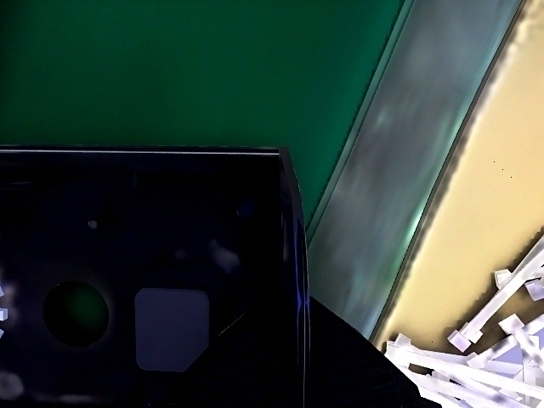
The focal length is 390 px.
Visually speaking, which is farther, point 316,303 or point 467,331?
point 467,331

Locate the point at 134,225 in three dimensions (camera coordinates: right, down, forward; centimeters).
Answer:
(-5.7, 0.9, 16.1)

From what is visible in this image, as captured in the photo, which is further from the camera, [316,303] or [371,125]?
[371,125]

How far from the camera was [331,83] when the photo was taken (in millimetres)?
162

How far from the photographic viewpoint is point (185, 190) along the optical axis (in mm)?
157

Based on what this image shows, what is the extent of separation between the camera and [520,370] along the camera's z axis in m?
0.147

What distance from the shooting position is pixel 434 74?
0.152 m

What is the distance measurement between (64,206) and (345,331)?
12.5 centimetres

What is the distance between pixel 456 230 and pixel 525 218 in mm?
27

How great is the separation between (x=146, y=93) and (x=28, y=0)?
2.51 inches

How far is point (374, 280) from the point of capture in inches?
6.42

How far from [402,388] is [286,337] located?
3.6 cm

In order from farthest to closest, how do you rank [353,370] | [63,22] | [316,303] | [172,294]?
[63,22] → [172,294] → [316,303] → [353,370]

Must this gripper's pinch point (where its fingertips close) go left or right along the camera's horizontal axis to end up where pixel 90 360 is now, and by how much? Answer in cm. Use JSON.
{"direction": "left", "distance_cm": 8.4}

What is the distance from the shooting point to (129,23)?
164mm

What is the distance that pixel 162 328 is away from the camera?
0.147 meters

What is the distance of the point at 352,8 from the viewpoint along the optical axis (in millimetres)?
158

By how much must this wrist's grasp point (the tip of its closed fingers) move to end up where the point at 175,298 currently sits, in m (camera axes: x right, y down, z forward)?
(-0.041, -0.007, 0.016)

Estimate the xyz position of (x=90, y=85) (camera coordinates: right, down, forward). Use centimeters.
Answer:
(-7.9, -5.2, 16.8)

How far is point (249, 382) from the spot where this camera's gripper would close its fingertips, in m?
0.038

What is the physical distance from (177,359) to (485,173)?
14.0cm

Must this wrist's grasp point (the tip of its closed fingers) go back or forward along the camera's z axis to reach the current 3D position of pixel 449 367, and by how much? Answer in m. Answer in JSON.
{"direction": "forward", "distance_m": 0.021}

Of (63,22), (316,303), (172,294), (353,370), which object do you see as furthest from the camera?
(63,22)

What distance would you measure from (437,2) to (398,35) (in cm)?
1.8

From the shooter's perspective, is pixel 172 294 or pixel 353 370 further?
pixel 172 294

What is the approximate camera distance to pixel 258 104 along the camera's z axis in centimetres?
16.5

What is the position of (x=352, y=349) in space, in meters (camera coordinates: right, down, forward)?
(0.021, 0.039, 0.103)
